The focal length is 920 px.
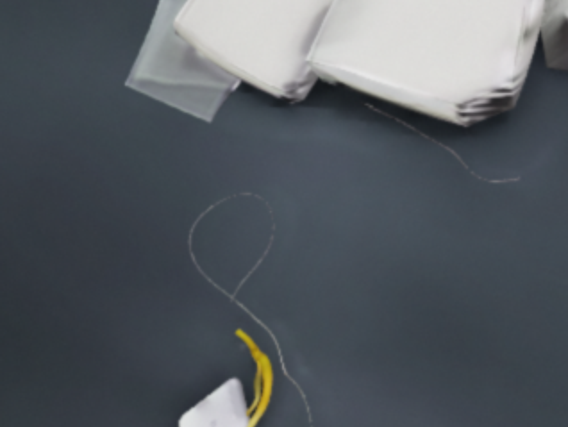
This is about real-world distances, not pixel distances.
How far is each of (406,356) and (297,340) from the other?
0.118 ft

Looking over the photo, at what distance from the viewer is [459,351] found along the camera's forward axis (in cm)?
29.7

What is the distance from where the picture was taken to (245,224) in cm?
31.6

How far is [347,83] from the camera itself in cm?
32.5

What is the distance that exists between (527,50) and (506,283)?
0.083 metres

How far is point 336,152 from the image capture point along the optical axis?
32.6 cm

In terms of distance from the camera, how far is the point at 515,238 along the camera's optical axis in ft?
1.026

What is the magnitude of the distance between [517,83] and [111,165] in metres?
0.144

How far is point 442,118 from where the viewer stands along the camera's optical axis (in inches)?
12.86

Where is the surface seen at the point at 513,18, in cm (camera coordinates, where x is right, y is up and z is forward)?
(7.9, 6.7, 31.9)

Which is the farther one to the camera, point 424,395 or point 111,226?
point 111,226

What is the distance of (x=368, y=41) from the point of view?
317mm

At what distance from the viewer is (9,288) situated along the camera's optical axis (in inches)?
12.14

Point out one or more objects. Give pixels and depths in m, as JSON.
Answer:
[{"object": "long white packet", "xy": [409, 36], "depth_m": 0.318}, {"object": "clear plastic sleeve", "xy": [200, 97], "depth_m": 0.334}, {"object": "white block", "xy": [202, 426], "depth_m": 0.284}]

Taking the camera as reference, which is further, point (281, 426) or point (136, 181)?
point (136, 181)

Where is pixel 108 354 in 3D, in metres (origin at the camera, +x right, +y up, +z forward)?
(-0.057, -0.046, 0.299)

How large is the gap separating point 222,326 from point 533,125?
13.2cm
